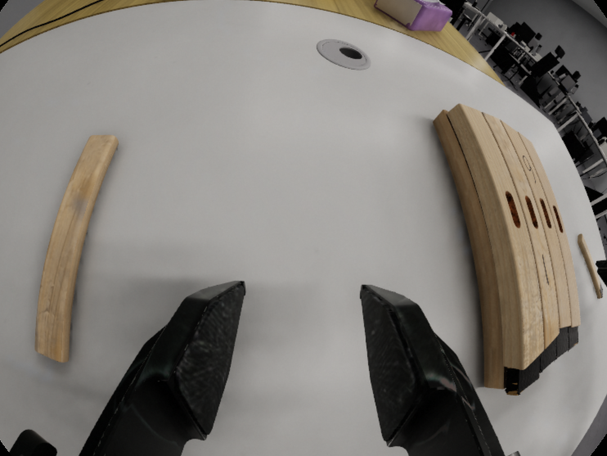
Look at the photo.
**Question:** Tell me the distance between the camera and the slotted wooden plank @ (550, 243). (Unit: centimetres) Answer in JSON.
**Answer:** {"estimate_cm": 14.5}

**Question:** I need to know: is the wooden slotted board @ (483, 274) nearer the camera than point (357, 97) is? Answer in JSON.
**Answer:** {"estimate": true}

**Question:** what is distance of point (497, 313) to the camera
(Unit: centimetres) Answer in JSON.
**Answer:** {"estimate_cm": 13.3}

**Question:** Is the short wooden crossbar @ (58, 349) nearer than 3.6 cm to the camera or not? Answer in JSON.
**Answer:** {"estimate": false}

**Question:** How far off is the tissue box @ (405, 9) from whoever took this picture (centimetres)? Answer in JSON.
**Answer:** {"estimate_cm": 28.6}

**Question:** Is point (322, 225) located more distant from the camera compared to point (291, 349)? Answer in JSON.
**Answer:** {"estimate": true}

